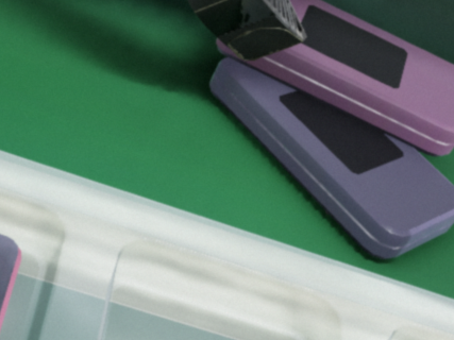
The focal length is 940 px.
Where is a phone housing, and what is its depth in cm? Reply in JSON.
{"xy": [384, 218], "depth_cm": 35.7}
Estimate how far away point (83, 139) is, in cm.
36.4
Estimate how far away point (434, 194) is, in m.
0.376
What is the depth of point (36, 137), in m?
0.357
